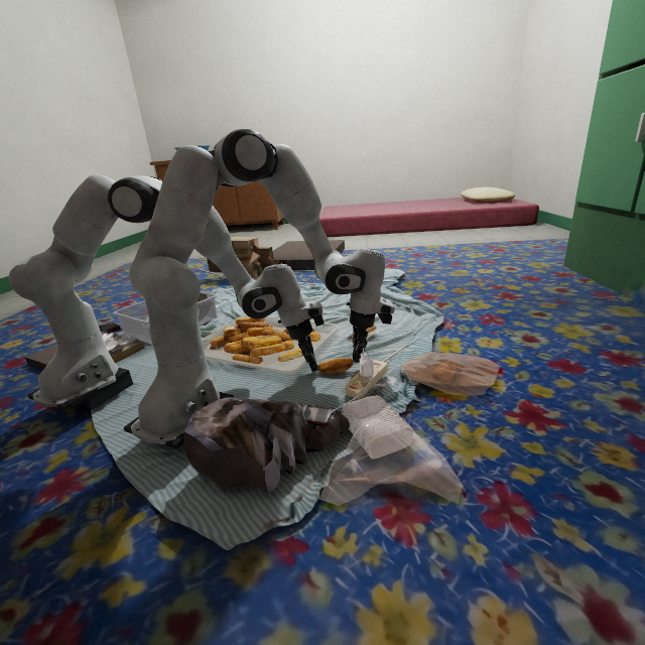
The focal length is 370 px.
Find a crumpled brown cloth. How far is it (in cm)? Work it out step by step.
Location: (273, 441)
Edges: (184, 442), (324, 448)
Span in pixels = √((324 − 184)² + (448 − 442)²) = 140 px
Physical span ≈ 30.1 cm
Distance = focal length × physical span ÷ span in pixels = 370 × 30.1 ÷ 140 = 79.5 cm
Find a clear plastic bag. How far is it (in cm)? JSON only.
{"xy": [365, 455], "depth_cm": 78.1}
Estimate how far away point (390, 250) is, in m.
2.693
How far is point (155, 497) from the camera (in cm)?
77.0
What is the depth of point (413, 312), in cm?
154.7
